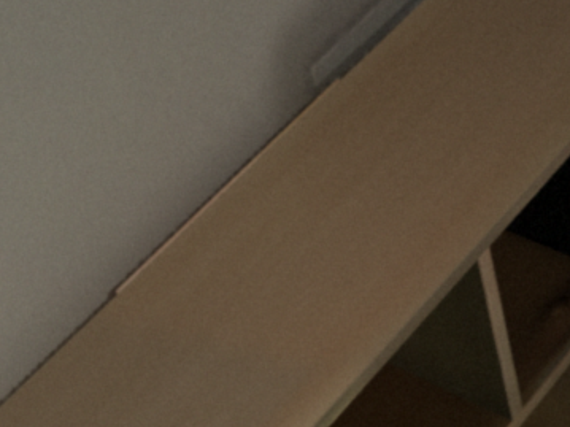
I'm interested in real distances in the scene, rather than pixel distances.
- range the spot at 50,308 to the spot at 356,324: 0.28 m
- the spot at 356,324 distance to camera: 1.48 m
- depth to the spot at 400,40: 1.74 m
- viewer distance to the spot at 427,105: 1.66 m
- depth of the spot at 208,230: 1.61 m
